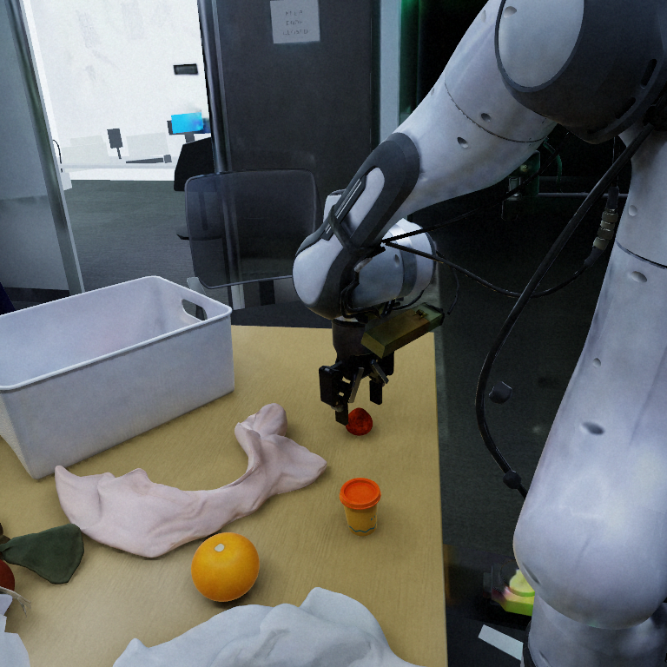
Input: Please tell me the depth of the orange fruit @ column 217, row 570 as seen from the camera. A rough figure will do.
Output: 0.61 m
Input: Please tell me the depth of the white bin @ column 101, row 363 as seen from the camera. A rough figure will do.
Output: 0.84 m
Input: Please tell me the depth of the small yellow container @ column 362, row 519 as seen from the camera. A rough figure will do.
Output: 0.71 m
